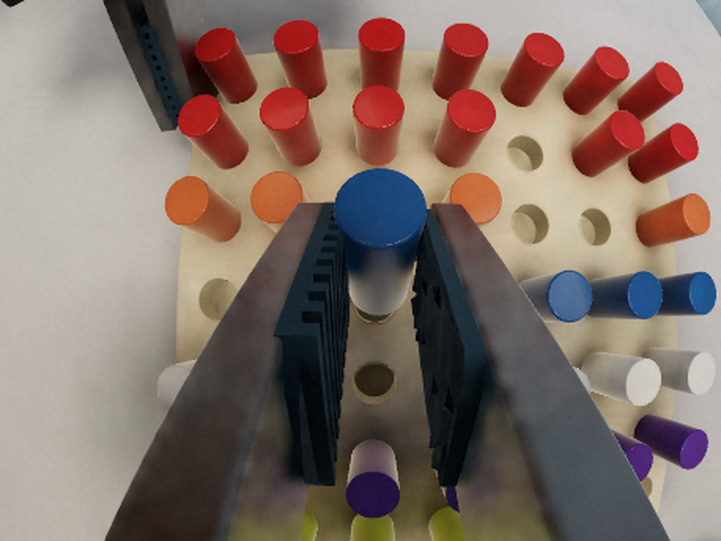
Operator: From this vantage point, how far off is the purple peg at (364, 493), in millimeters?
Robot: Roughly 95 millimeters from the viewpoint.
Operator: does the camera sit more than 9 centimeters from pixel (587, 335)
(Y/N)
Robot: Y
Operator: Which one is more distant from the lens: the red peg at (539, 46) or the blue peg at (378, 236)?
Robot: The red peg sits farther back.
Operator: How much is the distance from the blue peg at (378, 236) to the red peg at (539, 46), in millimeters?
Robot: I get 98 millimeters.
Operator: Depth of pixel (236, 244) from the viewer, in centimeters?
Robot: I'd estimate 13.2 centimeters.
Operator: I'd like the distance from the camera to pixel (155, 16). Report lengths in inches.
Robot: The depth is 3.6 inches.
